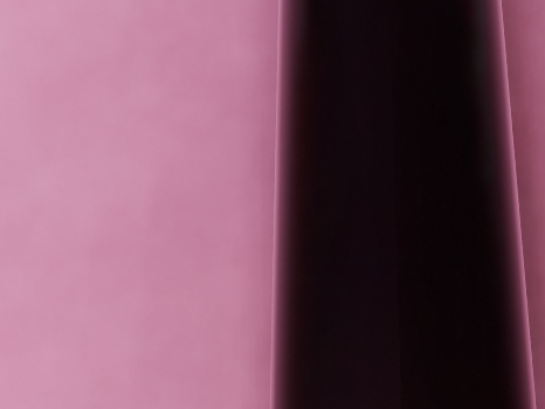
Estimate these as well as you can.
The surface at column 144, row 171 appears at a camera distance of 0.131 m.
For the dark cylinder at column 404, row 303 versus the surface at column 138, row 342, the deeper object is the surface at column 138, row 342.
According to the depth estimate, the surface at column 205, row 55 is 0.136 m from the camera.
